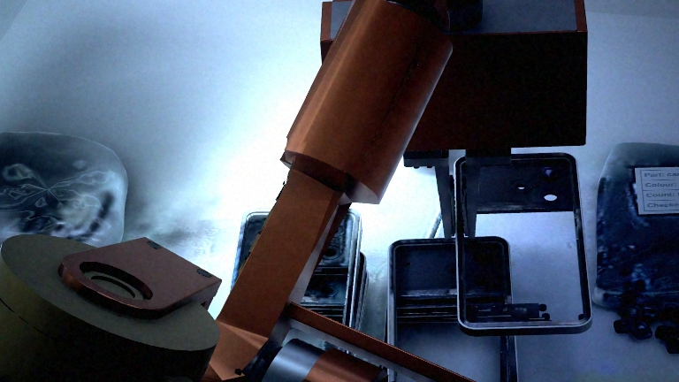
how far away is the point at (308,111) from the camera in this shot
[m]
Answer: 1.11 metres
What's the depth to the point at (394,95)? [m]
Answer: 1.11 metres
In this picture, how far from the camera is the point at (281,80)? [m]
Answer: 1.65 metres
Could you estimate how far the point at (347,376) is from the camera? [m]
Answer: 1.06 metres
